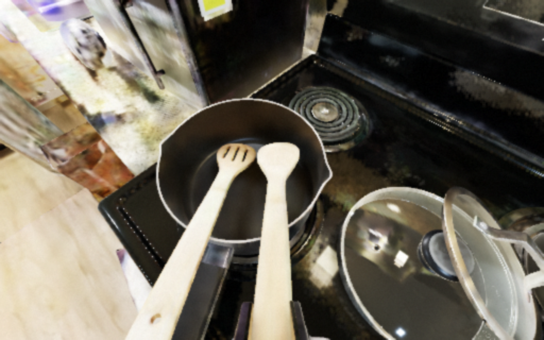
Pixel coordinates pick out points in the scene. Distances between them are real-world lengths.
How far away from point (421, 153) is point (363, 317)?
299 millimetres

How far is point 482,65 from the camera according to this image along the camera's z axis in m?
0.346

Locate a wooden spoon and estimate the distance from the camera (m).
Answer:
[277, 304], 0.123 m

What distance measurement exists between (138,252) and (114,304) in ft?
3.559

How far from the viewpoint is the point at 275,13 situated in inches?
17.53

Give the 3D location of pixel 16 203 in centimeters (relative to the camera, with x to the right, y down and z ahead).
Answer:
(-156.5, 20.5, 129.1)

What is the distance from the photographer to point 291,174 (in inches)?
13.65

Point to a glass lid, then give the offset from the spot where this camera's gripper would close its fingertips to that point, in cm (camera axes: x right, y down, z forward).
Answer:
(499, 291), offset (22.6, 3.2, 8.3)

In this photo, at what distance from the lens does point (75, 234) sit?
1200 mm

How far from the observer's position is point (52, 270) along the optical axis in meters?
1.105

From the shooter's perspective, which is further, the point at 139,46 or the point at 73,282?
the point at 73,282

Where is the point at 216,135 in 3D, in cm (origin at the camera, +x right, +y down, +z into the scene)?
(-9.3, -5.7, 35.0)

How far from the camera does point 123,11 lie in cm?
35.1

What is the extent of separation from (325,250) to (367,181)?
0.142 meters

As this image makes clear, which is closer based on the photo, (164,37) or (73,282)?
(164,37)

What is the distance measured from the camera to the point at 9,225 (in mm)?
1222

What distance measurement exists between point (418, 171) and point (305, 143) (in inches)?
8.61

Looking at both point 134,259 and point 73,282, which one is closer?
point 134,259

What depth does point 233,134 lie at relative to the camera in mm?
368
